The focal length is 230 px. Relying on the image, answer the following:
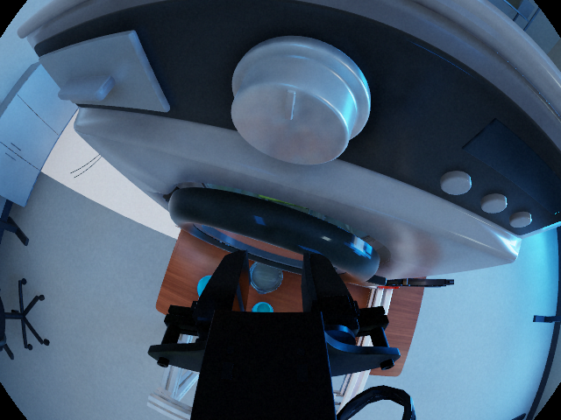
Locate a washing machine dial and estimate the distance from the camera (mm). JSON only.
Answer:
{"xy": [308, 111], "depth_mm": 58}

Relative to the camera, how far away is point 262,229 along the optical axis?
0.151 meters

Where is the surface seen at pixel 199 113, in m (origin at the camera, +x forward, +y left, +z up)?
(0.101, 0.041, 0.048)

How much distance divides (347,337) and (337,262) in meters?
0.094

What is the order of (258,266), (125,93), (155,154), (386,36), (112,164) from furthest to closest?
(258,266), (112,164), (155,154), (125,93), (386,36)

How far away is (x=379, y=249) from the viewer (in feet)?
0.861

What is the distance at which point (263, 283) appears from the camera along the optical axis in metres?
0.415

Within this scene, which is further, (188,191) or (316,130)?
(188,191)

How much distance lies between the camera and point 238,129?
0.245ft

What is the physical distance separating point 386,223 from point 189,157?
11.9 centimetres

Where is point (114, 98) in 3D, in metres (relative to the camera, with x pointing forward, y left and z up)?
(0.093, 0.094, 0.063)

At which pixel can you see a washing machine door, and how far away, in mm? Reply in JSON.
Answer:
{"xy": [213, 223], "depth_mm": 163}

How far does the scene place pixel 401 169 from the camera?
95mm

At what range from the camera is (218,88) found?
82 mm

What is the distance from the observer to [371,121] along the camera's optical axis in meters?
0.076

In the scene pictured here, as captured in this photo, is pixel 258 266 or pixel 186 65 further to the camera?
pixel 258 266

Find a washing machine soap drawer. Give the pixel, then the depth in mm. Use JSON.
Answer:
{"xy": [104, 64], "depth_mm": 68}

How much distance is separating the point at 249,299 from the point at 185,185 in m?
0.292

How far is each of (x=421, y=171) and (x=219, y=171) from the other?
0.347 feet

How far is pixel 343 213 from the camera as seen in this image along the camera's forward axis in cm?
12.9
